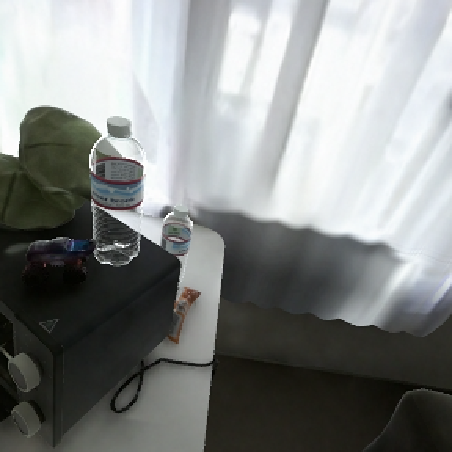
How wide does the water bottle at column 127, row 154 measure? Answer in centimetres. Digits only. 6.1
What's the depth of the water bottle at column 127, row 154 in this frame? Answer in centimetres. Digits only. 34.0
